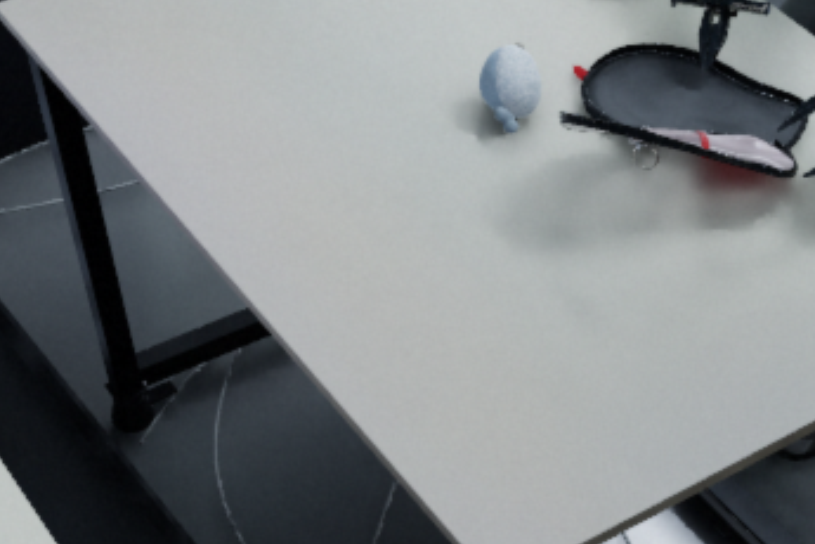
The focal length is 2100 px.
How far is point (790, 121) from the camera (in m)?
2.36
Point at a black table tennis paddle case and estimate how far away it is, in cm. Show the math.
Pixel: (679, 100)
Endpoints: (581, 90), (800, 136)
Apparent size = √((800 - 581)² + (136 - 90)²) = 224 px
Real size ≈ 27.1 cm
Distance from the camera = focal length × real size / apparent size = 2100 × 27.1 / 224 = 254.1 cm
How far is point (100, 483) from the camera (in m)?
3.18
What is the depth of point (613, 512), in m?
2.08
